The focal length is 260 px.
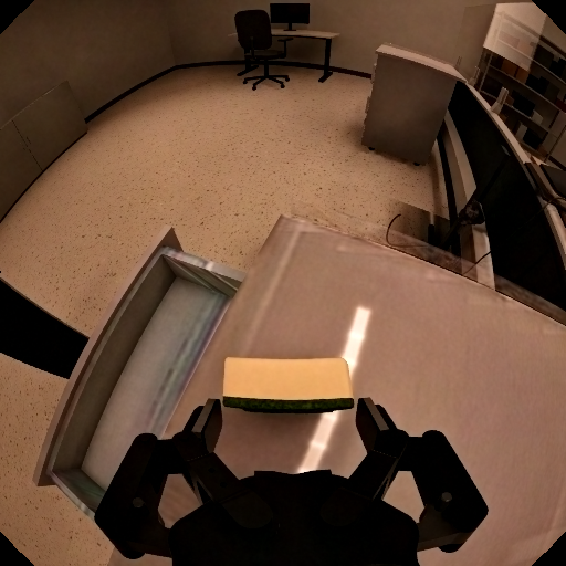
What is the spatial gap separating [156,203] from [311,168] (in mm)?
1122

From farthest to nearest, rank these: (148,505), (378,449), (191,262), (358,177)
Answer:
(358,177), (191,262), (378,449), (148,505)

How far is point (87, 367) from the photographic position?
348 mm

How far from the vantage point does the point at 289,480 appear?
8.0 cm

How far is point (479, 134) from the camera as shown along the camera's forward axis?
3.412 ft

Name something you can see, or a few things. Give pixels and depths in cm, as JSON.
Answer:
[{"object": "sponge", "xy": [297, 380], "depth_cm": 12.9}]

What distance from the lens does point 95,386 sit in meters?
0.359

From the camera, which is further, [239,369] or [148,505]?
[239,369]

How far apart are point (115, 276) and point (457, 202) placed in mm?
1955

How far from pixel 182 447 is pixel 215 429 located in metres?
0.035

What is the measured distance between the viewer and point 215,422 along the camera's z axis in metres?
0.129

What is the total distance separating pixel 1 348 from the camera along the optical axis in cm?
30.7

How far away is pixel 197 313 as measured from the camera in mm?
496

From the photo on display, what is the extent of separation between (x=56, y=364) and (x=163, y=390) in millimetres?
384

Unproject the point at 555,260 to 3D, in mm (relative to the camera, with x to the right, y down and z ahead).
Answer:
(774, -64, 441)

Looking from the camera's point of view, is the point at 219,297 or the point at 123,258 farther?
the point at 123,258

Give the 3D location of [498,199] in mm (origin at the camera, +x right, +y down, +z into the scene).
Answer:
(949, -368, 825)

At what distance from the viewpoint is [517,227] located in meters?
0.660
